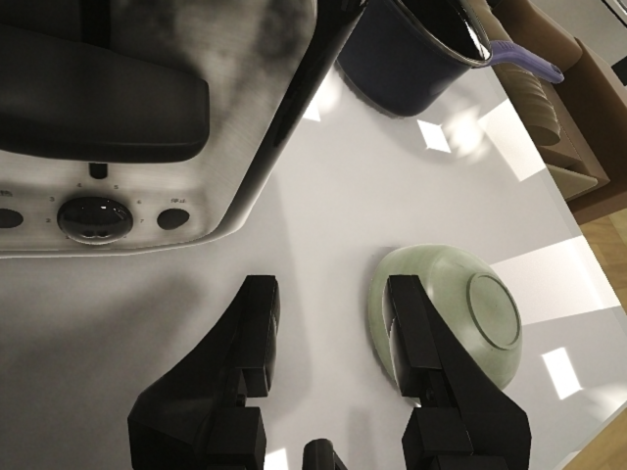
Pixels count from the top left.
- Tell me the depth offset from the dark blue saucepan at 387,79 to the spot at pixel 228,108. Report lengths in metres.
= -0.226
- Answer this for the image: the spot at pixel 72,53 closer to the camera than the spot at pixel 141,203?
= yep
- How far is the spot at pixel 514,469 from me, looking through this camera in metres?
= 0.088
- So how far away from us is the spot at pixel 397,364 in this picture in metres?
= 0.112
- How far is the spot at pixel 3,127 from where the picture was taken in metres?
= 0.063
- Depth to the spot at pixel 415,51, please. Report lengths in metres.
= 0.303
